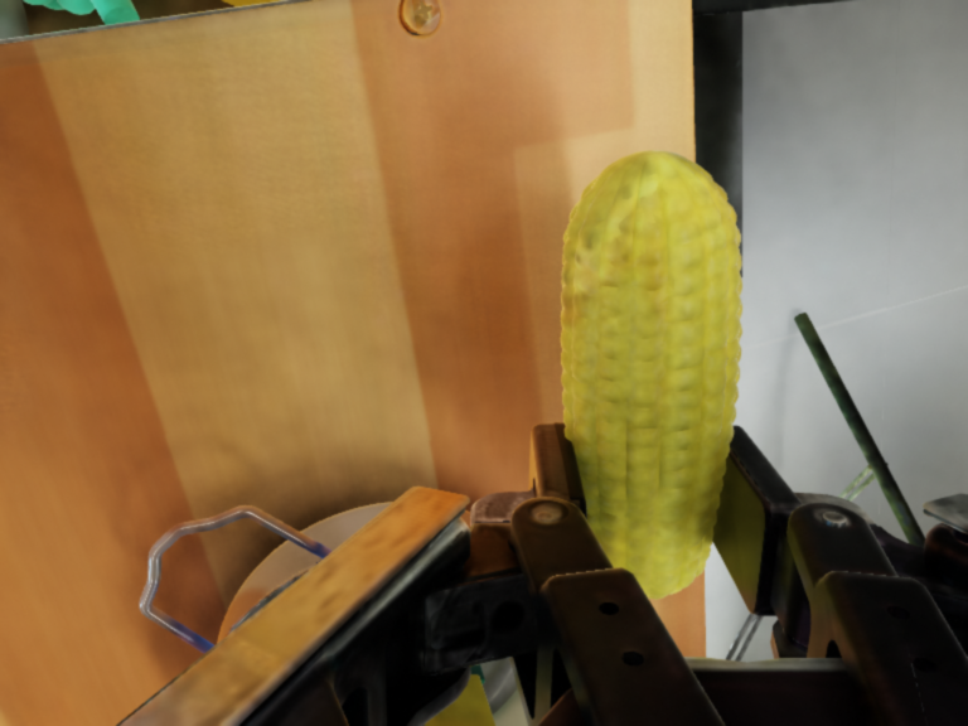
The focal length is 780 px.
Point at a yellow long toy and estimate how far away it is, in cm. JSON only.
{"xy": [647, 342], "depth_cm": 13.3}
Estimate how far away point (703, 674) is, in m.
0.09
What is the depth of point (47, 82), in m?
0.15
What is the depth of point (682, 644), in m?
0.25
